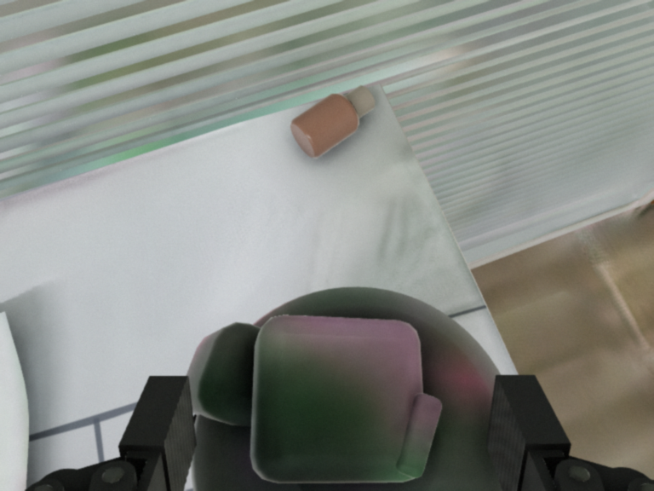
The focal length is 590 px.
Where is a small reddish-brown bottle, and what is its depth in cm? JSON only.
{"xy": [316, 135], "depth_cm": 36.8}
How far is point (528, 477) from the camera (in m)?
0.10
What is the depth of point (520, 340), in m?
1.11
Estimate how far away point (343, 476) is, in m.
0.12
